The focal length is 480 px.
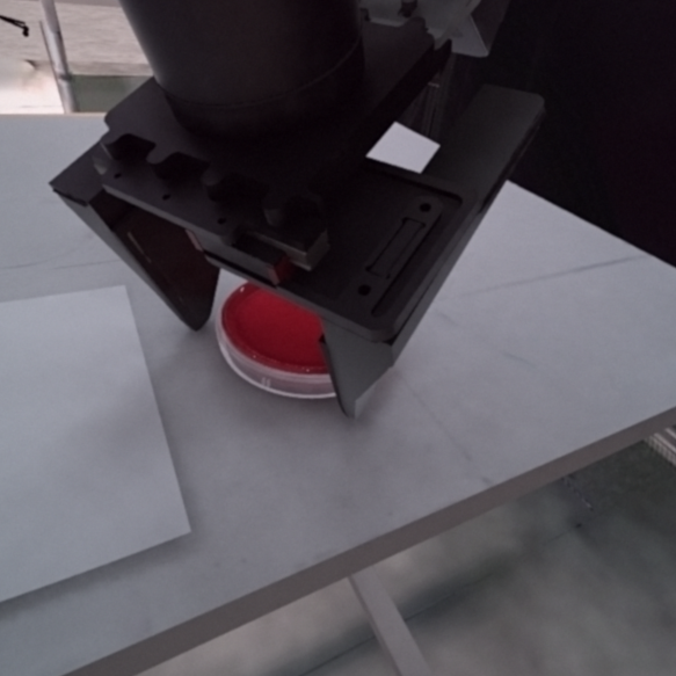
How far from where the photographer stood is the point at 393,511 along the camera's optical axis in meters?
0.159

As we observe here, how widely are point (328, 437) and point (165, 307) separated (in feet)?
0.363

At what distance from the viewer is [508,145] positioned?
0.458 ft

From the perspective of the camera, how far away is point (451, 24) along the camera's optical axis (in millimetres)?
142

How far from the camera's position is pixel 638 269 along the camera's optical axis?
1.067 feet

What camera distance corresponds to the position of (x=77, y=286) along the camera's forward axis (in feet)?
0.792

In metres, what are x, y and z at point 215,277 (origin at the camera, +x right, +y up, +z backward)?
(-0.056, 0.027, -0.218)

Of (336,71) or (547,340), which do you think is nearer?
(336,71)

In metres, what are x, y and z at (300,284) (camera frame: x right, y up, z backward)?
(-0.009, 0.013, -0.121)

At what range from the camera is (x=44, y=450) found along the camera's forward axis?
162mm

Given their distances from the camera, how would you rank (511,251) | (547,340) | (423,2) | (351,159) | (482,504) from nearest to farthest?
1. (351,159)
2. (423,2)
3. (482,504)
4. (547,340)
5. (511,251)

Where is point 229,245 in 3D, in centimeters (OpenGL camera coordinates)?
(-2.7, 2.3, -12.0)

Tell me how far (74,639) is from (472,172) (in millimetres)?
162

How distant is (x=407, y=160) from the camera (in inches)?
18.33

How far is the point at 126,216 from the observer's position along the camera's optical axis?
6.72 inches

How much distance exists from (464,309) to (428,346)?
1.73 inches

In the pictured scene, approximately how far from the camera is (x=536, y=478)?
18.7 centimetres

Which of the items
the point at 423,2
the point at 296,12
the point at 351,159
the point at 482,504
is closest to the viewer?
the point at 296,12

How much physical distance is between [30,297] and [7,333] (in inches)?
1.19

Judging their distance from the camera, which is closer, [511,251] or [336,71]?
[336,71]

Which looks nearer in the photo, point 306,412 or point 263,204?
point 263,204

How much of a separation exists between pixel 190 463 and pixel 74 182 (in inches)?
4.09
